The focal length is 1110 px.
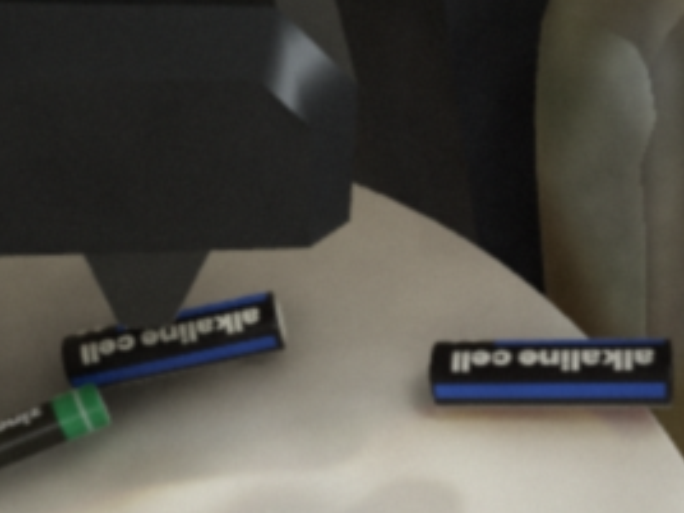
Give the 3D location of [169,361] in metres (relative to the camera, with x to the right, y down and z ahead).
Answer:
(-0.038, 0.024, 0.253)

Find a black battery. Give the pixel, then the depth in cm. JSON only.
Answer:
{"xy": [179, 350], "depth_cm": 25.2}

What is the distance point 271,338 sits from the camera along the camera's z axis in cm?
25.2

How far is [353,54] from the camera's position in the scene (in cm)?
51.5

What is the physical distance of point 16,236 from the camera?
127 mm

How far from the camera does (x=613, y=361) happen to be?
217mm

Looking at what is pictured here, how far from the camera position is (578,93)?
0.415 metres

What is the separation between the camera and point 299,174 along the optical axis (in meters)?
0.126

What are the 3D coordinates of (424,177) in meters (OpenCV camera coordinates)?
(0.039, -0.036, 0.518)

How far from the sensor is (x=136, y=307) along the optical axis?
22.7 cm

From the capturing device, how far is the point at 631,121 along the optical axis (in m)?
0.396
